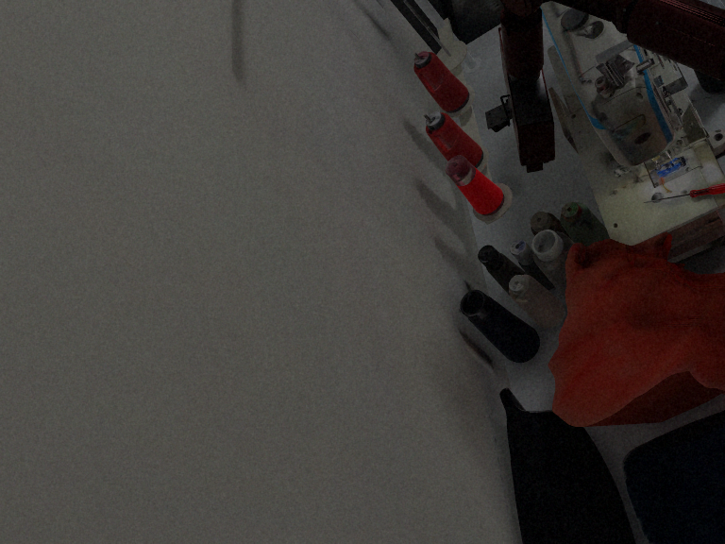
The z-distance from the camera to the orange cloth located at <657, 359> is 100.8 centimetres.
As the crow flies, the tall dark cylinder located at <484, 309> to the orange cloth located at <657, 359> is 28.4 centimetres.
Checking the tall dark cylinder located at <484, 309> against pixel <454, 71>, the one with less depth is the tall dark cylinder located at <484, 309>.
